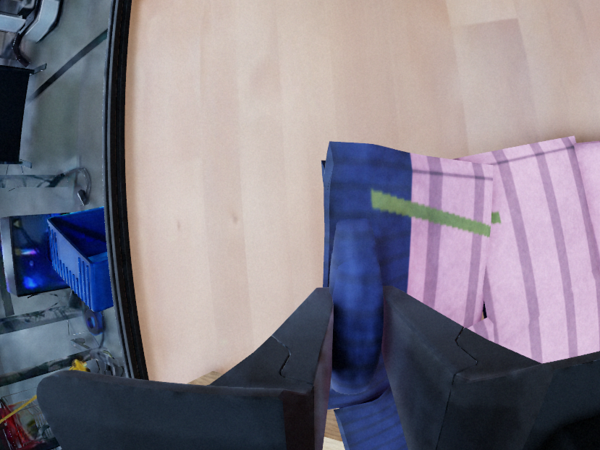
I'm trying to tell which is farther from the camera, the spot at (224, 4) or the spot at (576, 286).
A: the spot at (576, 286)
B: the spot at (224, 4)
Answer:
B
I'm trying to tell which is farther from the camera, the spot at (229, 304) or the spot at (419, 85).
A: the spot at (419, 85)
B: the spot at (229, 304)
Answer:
B
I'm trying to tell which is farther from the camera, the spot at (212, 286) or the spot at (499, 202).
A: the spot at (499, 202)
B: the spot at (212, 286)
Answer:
B
